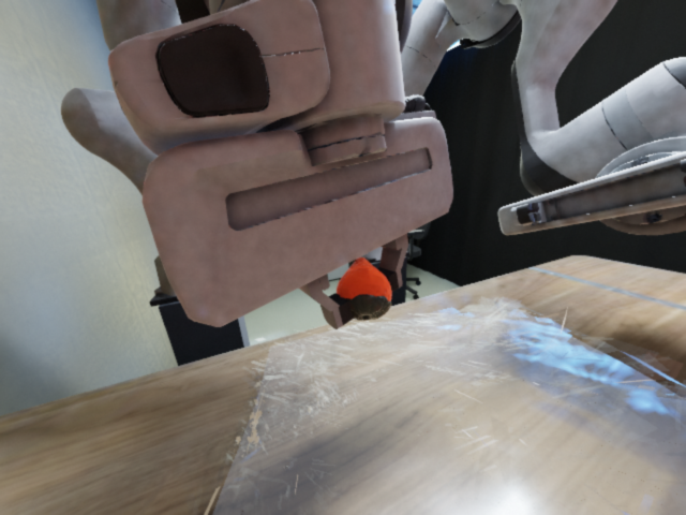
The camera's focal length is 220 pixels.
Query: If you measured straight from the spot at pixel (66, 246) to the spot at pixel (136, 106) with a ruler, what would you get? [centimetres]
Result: 121.1
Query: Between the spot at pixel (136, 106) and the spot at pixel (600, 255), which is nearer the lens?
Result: spot at pixel (136, 106)
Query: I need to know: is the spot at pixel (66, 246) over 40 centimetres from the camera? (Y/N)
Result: Y
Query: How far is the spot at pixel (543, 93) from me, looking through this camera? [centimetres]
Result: 34.4
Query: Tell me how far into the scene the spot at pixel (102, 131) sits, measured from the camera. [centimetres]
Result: 34.1
